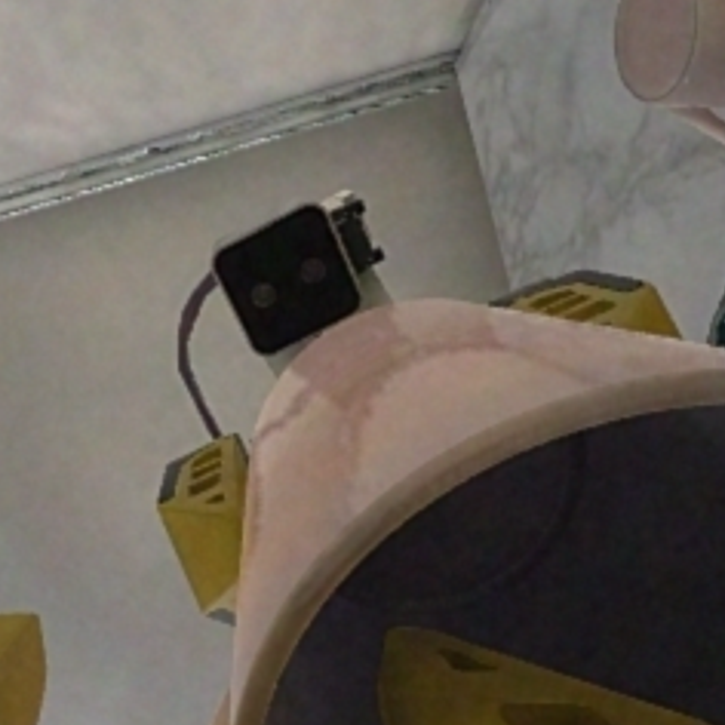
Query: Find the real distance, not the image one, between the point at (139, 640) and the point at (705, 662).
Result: Close to 30.0 inches.
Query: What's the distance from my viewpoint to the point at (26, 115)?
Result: It's about 24.3 inches away.
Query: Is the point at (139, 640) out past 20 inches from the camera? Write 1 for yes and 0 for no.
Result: 1
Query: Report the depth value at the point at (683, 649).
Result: The camera is 5.2 inches from the point at (683, 649).
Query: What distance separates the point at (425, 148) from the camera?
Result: Maybe 33.4 inches.
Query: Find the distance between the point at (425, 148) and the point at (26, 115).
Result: Looks like 17.8 inches.
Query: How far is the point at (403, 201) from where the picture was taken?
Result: Roughly 33.0 inches from the viewpoint.
